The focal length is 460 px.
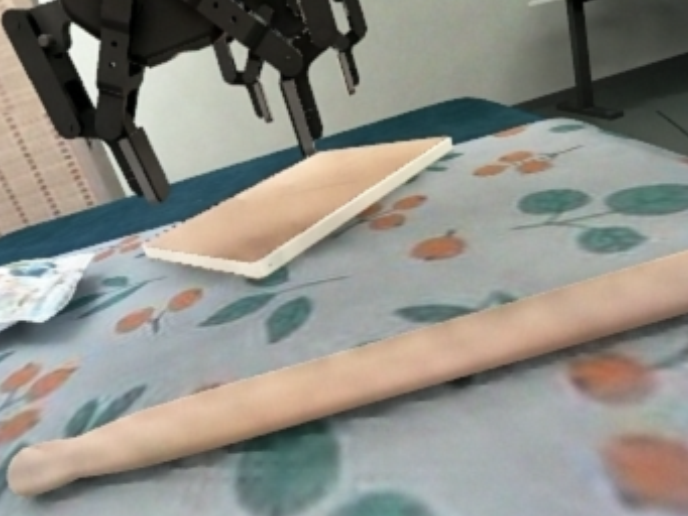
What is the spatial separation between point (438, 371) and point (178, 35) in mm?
170

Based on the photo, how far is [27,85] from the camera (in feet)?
1.947

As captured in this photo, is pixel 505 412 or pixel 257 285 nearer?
pixel 505 412

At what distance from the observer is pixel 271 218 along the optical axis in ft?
0.997

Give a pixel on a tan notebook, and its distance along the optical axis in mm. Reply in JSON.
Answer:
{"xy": [243, 224], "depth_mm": 309}

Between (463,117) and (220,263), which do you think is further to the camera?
(463,117)

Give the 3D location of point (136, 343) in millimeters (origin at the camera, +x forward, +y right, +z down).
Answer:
(217, -105, 41)

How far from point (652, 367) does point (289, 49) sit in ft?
0.556

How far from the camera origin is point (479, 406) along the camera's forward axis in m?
0.137

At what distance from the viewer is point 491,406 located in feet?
0.446

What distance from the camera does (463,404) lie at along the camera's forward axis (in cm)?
13.9

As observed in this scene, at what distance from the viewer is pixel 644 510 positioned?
10.5 cm

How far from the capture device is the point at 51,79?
7.34 inches

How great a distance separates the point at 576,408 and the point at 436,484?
0.041 m

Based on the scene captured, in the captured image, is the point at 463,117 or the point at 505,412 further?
the point at 463,117

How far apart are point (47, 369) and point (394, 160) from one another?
0.264 metres

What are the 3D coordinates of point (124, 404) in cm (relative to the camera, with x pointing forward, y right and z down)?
(17.5, -8.9, 5.6)

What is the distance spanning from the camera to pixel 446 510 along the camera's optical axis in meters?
0.112
